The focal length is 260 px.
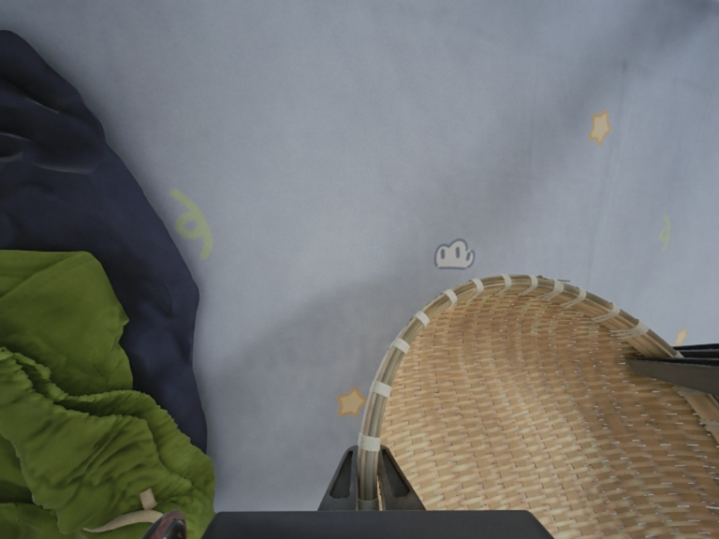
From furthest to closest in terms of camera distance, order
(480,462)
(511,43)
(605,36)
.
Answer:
1. (605,36)
2. (511,43)
3. (480,462)

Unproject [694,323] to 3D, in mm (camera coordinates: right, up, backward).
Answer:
(600, -97, -470)

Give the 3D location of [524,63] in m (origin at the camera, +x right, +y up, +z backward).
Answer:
(0.164, 0.205, -0.260)

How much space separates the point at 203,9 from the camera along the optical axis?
0.182 meters

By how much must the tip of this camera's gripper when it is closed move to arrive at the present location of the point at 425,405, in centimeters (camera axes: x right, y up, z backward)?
(4.9, 0.4, -5.2)

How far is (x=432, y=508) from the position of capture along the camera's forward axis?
0.616 feet

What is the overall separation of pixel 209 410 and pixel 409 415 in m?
0.189

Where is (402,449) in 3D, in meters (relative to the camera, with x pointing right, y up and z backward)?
(0.032, -0.135, -0.196)

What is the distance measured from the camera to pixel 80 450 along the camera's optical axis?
14.8cm

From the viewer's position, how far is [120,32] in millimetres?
173

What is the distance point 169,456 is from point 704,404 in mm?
403

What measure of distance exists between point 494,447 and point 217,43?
1.232 ft

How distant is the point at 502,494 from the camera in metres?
0.202

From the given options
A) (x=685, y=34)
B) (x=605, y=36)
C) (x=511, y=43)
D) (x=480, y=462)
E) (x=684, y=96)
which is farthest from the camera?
(x=684, y=96)

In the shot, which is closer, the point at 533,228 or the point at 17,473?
the point at 17,473

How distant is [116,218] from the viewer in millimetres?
164

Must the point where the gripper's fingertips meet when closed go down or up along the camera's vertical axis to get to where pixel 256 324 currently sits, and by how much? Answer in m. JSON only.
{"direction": "up", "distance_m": 0.065}

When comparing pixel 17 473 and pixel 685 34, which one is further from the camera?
pixel 685 34

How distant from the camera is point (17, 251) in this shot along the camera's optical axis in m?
0.150

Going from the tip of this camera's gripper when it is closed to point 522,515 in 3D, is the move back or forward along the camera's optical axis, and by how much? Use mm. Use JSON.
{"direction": "back", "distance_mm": 77}

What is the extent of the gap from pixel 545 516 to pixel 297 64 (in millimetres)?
400

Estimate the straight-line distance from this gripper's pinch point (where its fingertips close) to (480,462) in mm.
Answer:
108

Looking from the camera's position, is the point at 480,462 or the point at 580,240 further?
the point at 580,240

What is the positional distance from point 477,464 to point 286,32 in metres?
0.366

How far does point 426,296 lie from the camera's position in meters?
0.291

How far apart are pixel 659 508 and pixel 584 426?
0.064 m

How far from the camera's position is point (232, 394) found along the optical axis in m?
0.253
